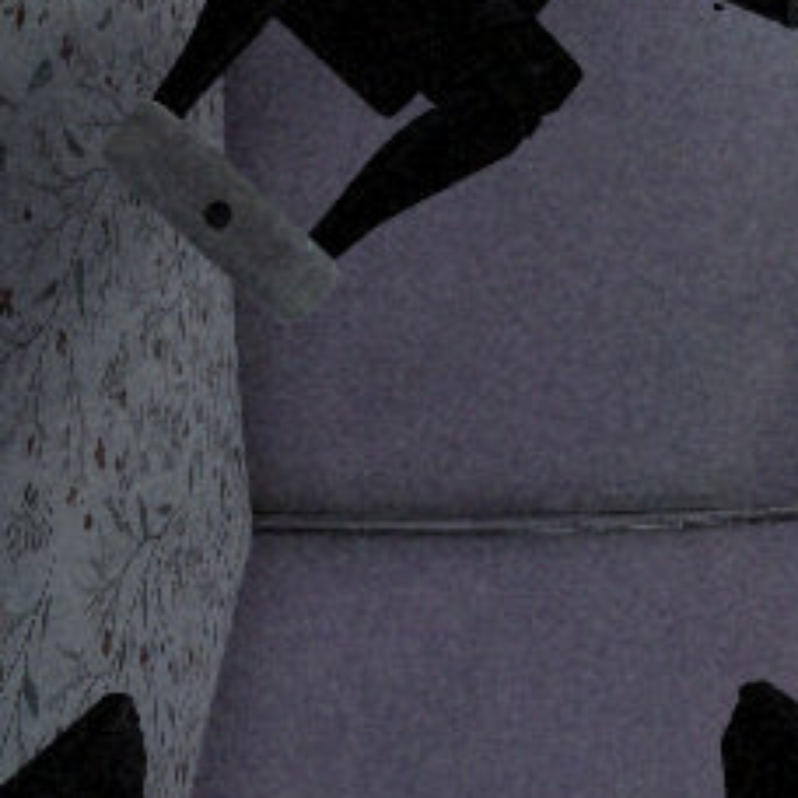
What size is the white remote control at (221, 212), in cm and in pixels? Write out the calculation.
True span ~ 5.3 cm
Edge pixels: (119, 121), (321, 300)
Span in pixels = sqrt((321 - 119)**2 + (300 - 121)**2) = 270 px
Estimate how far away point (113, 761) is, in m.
0.090
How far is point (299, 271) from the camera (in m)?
0.156
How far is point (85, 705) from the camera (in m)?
0.375
